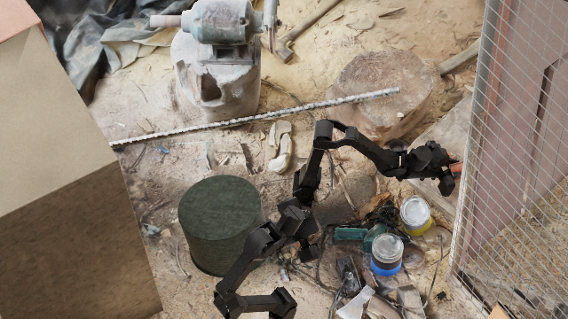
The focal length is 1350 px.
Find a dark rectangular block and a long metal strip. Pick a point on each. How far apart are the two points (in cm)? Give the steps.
Dark rectangular block: at (344, 268), depth ≈ 418.1 cm
Long metal strip: at (167, 133), depth ≈ 445.4 cm
Difference across the image ≈ 71.2 cm
Depth difference = 445.4 - 418.1 = 27.3 cm
Total distance = √(difference across the image² + depth difference²) = √(71.2² + 27.3²) = 76.3 cm
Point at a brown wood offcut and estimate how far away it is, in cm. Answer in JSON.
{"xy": [372, 206], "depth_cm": 433.0}
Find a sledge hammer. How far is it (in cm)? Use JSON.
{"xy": [307, 23], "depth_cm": 474.6}
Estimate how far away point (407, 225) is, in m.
4.213
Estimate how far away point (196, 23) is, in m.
4.198
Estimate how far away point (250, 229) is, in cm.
400.9
